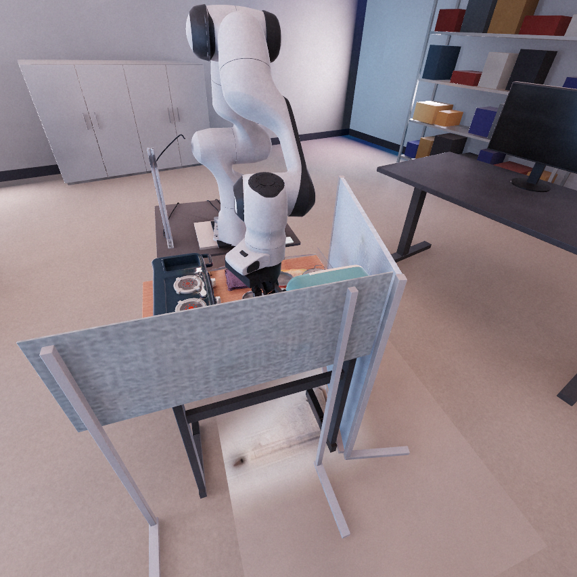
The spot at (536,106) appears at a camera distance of 1663 mm.
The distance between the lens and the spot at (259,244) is 665 mm.
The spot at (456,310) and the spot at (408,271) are 455 mm apart.
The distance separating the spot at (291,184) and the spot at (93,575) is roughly 1314 mm.
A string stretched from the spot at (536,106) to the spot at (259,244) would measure 1891 mm.
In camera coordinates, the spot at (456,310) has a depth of 2079 mm.
